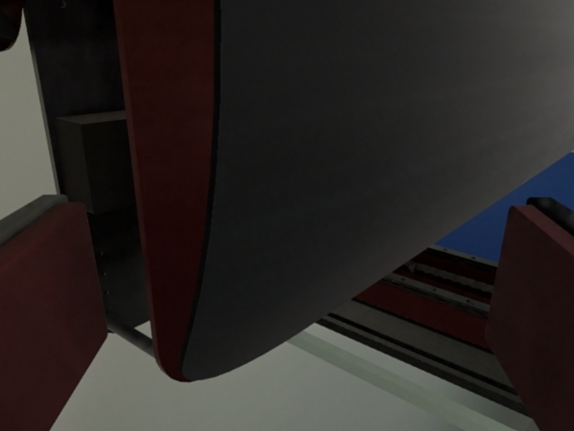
Pixel (446, 170), left or right of the fingertips, and how much? Tell me briefly.
Approximately 3.7 centimeters to the right.
Pixel (358, 241), left or right of the fingertips, and how much? Tell me briefly.
Approximately 1.3 centimeters to the right.
Pixel (353, 32), left or right of the fingertips, and how much? Tell me briefly.
Approximately 0.8 centimeters to the right.
How far does the TCP still need to travel forward to reach the level of pixel (358, 241)? Tell me briefly.
Around 2.7 centimeters forward.
Give the up/down error between the gripper's forward axis and pixel (353, 32), measured in the wrist camera view. Answer in a sentence.
Go 3.4 centimeters up.
